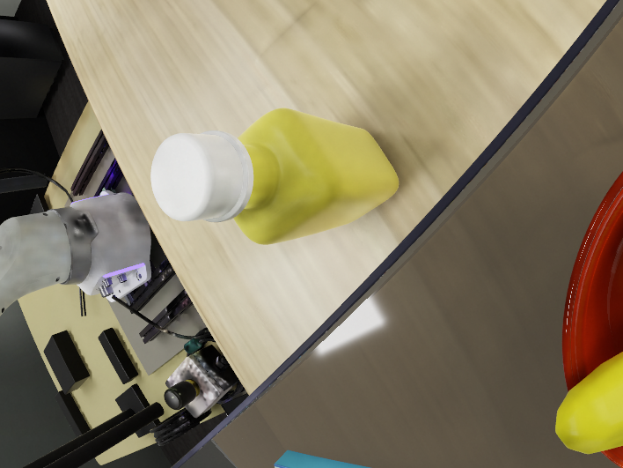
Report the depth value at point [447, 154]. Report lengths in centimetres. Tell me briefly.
The distance between the lens and point [447, 154] is 19.9 cm.

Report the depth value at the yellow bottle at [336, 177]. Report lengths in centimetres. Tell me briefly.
The distance between the lens and the yellow bottle at [336, 177] is 14.0 cm.

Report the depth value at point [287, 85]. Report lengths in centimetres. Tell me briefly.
The distance between the lens and point [287, 85] is 23.7 cm.

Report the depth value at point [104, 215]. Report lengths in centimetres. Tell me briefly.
The distance between the lens and point [104, 215] is 55.4 cm.

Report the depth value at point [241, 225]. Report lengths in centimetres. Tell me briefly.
The distance between the lens and point [241, 225] is 15.0 cm.

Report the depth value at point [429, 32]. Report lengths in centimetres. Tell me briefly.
The distance between the lens and point [429, 32] is 19.1 cm.

